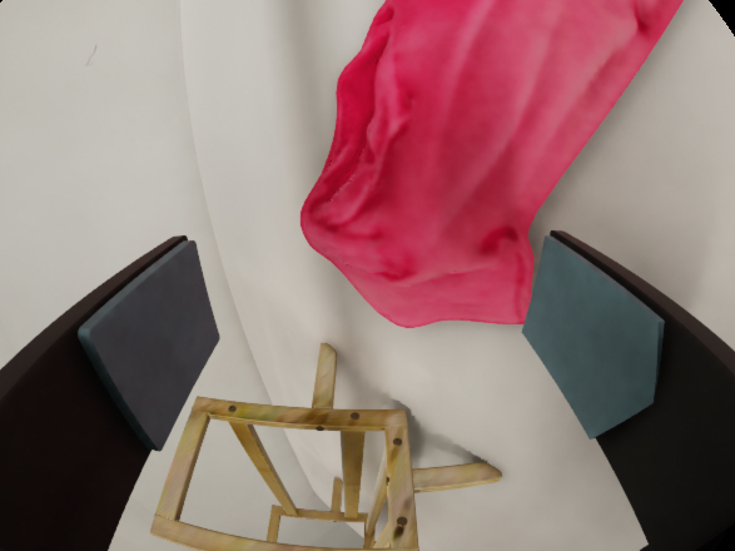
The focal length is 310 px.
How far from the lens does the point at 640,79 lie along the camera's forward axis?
69 mm

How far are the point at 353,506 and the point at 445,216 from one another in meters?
0.491

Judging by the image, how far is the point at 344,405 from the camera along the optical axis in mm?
357

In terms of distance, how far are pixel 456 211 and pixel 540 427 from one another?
0.496 ft

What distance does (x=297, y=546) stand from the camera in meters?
0.149

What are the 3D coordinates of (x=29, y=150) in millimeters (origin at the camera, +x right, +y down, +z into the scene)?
(-497, -189, 231)

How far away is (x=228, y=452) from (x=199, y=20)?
84.6 cm

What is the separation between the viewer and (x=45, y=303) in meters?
0.296

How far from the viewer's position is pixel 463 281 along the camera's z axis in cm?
14.3

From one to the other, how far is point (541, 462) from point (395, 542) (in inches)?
4.57

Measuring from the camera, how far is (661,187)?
0.080 meters

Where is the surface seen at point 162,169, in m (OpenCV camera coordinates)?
(-0.332, -0.174, 0.407)

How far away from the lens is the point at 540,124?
9.3cm

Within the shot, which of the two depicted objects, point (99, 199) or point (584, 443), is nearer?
point (584, 443)

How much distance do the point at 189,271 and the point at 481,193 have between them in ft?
0.349

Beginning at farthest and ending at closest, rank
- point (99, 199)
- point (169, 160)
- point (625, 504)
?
point (169, 160)
point (99, 199)
point (625, 504)

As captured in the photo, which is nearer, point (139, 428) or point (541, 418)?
point (139, 428)

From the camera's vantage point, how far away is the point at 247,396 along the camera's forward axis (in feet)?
2.018

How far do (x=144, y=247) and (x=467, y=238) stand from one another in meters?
0.498

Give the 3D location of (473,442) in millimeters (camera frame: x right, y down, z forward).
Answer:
(86, 133, 213)

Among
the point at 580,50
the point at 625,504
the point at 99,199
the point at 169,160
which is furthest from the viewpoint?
the point at 169,160

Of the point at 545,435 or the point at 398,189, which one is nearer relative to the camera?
the point at 398,189

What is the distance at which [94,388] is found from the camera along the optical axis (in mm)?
32
